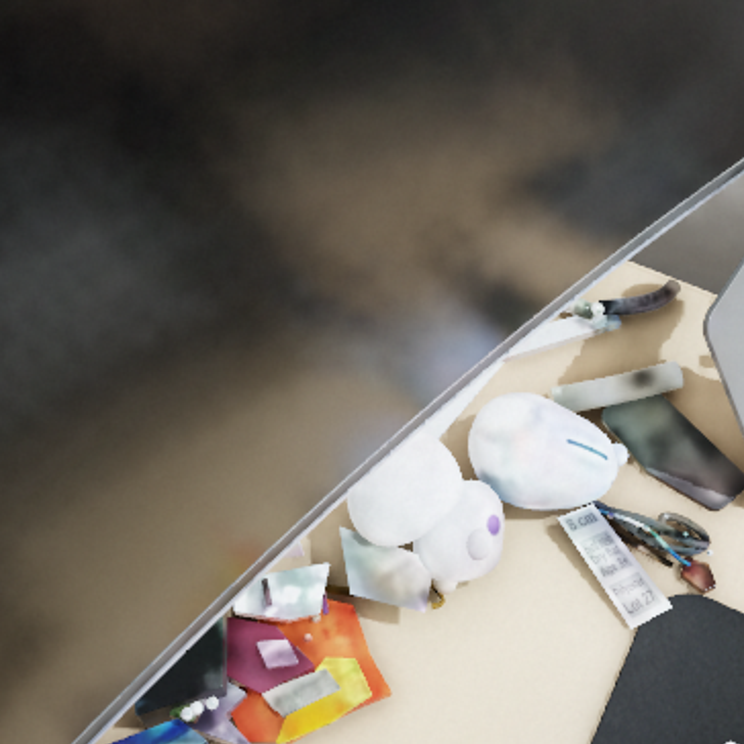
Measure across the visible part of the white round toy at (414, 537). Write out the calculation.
Physical size ≈ 7.7 cm
Edges: (356, 596), (472, 480)
Size in pixels = √((472 - 356)² + (596 - 480)²) = 164 px
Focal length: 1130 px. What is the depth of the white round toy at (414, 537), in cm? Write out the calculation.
Depth = focal length × physical size / size in pixels = 1130 × 7.7 / 164 = 53.1 cm
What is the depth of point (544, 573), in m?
0.559
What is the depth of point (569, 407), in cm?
59.8
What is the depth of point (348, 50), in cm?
29.0
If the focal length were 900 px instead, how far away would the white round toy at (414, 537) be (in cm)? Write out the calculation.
Depth = focal length × physical size / size in pixels = 900 × 7.7 / 164 = 42.3 cm
